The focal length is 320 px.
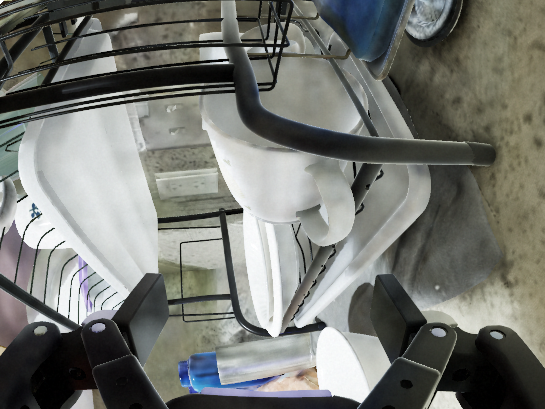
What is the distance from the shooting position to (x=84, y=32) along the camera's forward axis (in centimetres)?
22.2

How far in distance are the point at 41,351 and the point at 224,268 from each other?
916 millimetres

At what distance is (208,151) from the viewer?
526 millimetres

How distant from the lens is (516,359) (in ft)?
0.20

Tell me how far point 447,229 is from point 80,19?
0.42 m

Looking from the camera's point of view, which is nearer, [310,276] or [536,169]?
[536,169]

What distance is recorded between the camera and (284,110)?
0.26 metres

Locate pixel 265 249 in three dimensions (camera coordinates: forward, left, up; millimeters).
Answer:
(374, 8, -53)

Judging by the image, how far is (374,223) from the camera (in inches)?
10.11

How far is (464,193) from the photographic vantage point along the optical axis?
0.18 meters

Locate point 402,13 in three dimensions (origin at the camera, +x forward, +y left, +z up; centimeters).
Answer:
(12.7, -6.2, 9.2)

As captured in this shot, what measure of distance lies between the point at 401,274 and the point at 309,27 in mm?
214

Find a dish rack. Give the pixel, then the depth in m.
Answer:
(70, 189), 0.188 m

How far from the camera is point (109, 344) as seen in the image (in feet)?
0.24

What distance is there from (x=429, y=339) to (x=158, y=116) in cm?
44.5

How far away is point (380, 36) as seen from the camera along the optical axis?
0.15m

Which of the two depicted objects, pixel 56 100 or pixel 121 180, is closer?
pixel 56 100

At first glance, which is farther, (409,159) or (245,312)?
(245,312)
